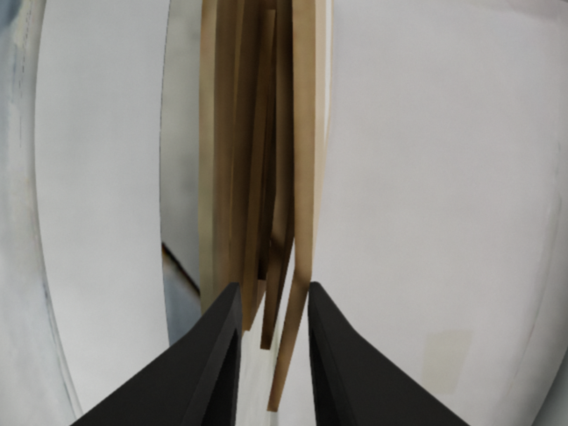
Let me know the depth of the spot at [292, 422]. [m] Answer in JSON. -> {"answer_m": 0.429}
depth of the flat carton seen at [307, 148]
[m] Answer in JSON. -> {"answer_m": 0.086}
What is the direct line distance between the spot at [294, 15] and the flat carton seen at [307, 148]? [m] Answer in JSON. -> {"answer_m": 0.033}
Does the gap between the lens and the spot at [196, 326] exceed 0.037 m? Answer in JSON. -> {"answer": true}
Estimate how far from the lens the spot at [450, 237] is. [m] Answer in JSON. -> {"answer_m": 0.337}
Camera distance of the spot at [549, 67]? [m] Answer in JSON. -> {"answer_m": 0.273}
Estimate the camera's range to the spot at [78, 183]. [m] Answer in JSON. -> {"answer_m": 0.431}
